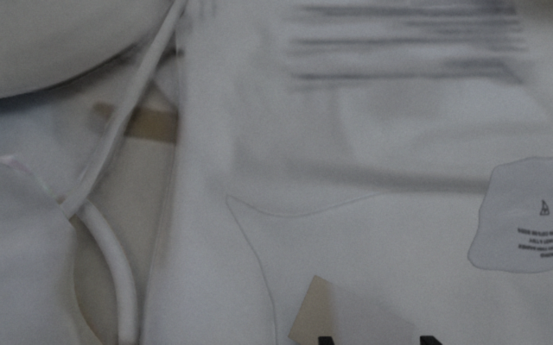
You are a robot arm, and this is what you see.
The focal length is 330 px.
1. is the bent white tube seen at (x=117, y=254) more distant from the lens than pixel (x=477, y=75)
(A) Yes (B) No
B
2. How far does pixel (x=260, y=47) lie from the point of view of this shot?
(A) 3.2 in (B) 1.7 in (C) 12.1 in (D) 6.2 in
C
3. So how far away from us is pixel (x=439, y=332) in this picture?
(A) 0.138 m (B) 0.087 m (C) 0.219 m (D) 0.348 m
C
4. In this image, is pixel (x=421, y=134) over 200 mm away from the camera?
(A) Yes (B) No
A
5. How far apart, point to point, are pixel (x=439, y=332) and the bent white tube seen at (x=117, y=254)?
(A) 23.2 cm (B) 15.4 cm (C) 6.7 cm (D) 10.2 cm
A
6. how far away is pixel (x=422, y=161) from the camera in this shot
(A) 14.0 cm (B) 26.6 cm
B
